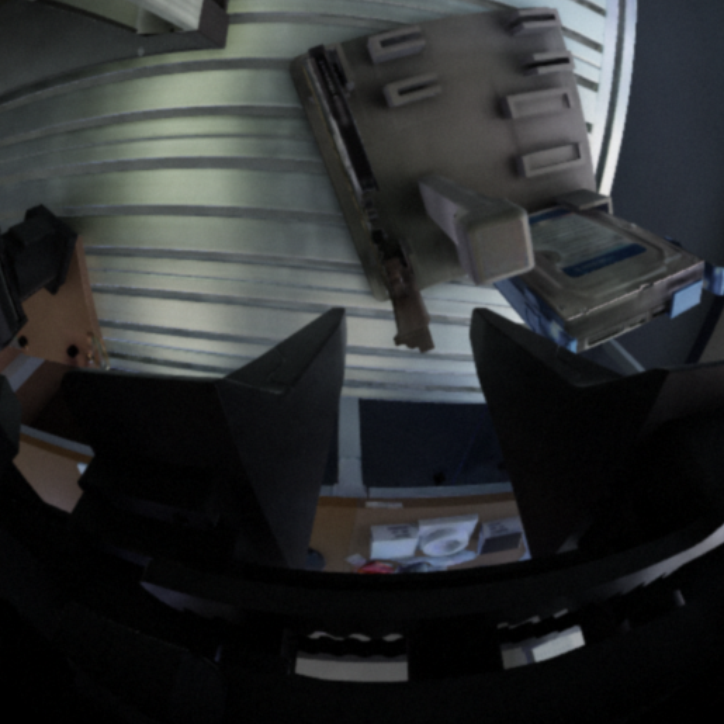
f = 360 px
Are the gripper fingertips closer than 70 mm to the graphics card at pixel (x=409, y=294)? no
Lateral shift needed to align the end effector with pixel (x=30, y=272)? left 294 mm
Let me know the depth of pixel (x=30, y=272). approximately 196 mm
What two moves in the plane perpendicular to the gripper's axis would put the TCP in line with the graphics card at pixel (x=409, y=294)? right 10 mm / down 37 mm
